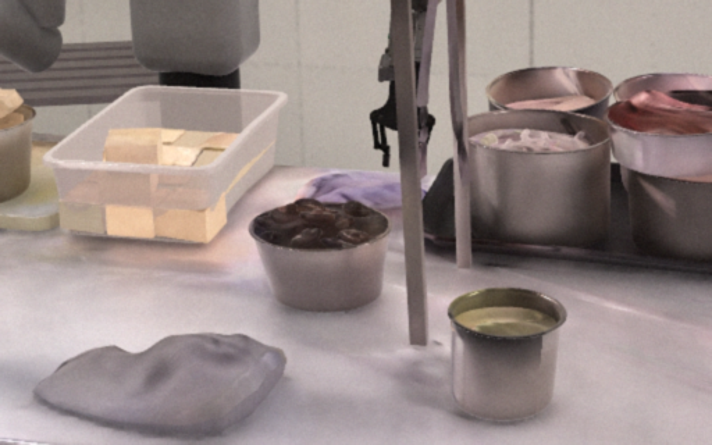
The steel container at (x=486, y=390) lies at roughly 6.8 ft from the camera.
The z-distance from the camera to the spot at (x=480, y=427) is 6.8 ft.
The range from the camera to the small steel pot at (x=308, y=273) is 7.7 ft.
The 3D distance between the steel container at (x=486, y=390) and the clear plastic tub at (x=98, y=189) comes to 2.5 ft.
